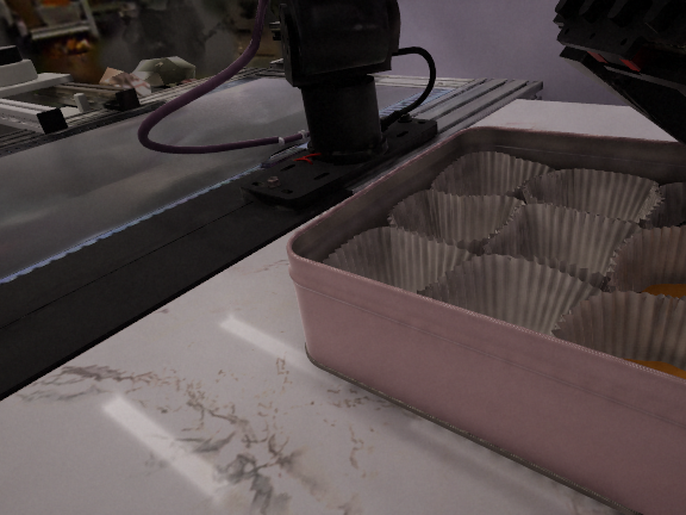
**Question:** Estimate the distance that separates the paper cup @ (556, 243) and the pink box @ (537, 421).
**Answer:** 126mm

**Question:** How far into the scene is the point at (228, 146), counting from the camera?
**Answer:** 476mm

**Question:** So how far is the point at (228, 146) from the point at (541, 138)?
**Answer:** 290mm

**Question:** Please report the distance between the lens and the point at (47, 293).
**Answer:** 324mm

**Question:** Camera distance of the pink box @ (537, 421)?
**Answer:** 158mm

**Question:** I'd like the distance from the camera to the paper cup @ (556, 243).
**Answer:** 257mm

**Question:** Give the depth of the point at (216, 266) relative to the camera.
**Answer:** 325mm

